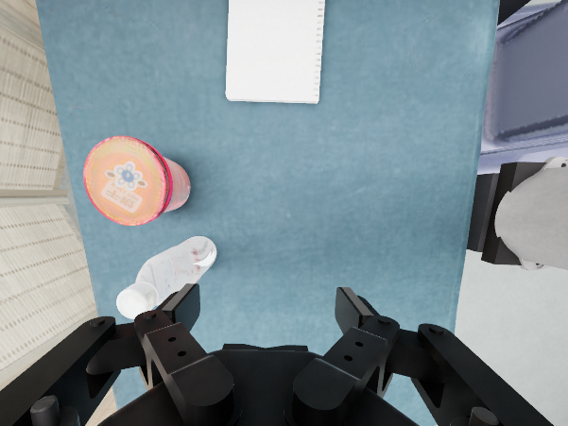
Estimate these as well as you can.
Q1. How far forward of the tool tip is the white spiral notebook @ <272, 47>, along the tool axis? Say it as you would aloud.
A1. Two hundred seventy-two millimetres.

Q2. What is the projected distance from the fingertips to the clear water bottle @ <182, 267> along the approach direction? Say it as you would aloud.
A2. One hundred thirty-one millimetres.

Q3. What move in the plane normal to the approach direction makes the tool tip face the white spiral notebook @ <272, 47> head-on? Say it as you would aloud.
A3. Right by four millimetres and up by two hundred ninety-one millimetres.

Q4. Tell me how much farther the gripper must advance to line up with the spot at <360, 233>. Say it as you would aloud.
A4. Two hundred seventy-nine millimetres.

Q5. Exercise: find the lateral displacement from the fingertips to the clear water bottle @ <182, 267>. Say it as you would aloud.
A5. Left by one hundred six millimetres.

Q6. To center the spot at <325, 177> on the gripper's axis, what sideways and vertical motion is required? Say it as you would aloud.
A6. Right by ninety-seven millimetres and up by ninety-six millimetres.

